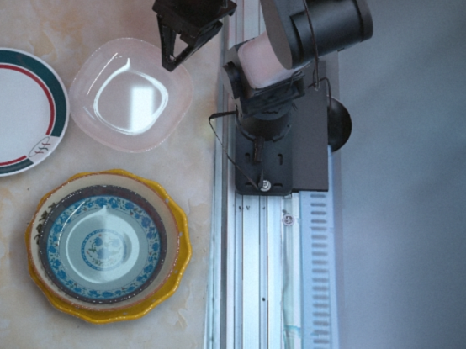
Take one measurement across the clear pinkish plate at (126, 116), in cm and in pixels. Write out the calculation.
Physical span ≈ 13.9 cm
Edges: (84, 63), (175, 128)
Span in the image = sqrt((175 - 84)^2 + (128 - 63)^2) = 112 px
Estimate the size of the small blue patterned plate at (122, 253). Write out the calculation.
Physical span ≈ 15.0 cm
Edges: (38, 244), (167, 244)
Span in the image = 167 - 38 = 129 px
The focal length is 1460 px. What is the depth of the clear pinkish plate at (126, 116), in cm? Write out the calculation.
Distance from the camera = focal length * physical span / span in the image = 1460 * 13.9 / 112 = 181.2 cm
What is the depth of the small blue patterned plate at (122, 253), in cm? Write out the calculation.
Distance from the camera = focal length * physical span / span in the image = 1460 * 15.0 / 129 = 169.8 cm
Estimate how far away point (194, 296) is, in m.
1.732
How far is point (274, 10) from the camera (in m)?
1.433
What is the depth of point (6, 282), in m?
1.732
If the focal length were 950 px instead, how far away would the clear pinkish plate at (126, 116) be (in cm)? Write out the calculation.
Distance from the camera = focal length * physical span / span in the image = 950 * 13.9 / 112 = 117.9 cm
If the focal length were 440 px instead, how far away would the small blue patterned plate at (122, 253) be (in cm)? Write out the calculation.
Distance from the camera = focal length * physical span / span in the image = 440 * 15.0 / 129 = 51.2 cm
